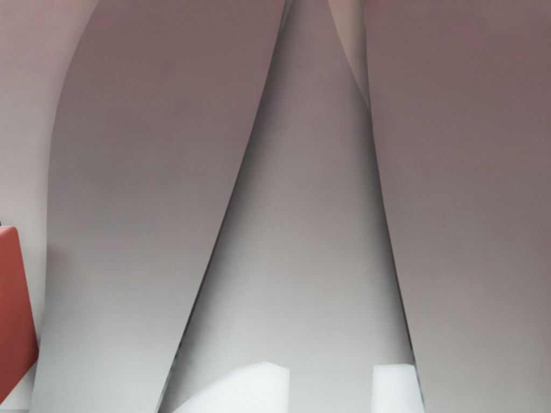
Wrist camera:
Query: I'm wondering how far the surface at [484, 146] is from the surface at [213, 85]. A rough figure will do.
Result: 5 centimeters.
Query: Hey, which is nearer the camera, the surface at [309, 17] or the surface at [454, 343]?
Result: The surface at [454, 343].
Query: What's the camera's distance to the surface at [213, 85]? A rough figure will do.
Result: 9 centimeters.
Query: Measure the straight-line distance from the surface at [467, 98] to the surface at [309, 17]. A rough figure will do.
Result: 4 centimeters.
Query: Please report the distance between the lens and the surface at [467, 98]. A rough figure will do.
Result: 9 centimeters.
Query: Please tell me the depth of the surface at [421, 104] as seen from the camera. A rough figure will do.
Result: 9 centimeters.
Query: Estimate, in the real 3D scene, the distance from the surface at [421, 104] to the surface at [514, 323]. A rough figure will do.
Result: 4 centimeters.
